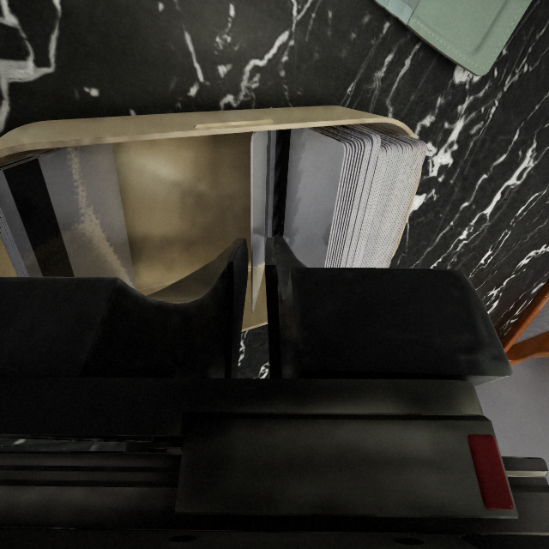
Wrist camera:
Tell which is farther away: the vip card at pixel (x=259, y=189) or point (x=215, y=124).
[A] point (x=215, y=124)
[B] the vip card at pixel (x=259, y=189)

[B] the vip card at pixel (x=259, y=189)

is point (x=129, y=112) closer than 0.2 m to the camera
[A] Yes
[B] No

[A] Yes

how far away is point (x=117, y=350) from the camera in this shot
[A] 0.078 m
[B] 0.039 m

[B] 0.039 m

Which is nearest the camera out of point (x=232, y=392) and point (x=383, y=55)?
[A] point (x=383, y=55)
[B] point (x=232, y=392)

[B] point (x=232, y=392)

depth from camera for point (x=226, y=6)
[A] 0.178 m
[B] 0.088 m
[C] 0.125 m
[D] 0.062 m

[C] 0.125 m

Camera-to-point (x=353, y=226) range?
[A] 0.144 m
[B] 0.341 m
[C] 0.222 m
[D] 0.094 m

[A] 0.144 m

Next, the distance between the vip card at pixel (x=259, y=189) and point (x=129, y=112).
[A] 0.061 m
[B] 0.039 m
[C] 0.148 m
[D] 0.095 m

[A] 0.061 m

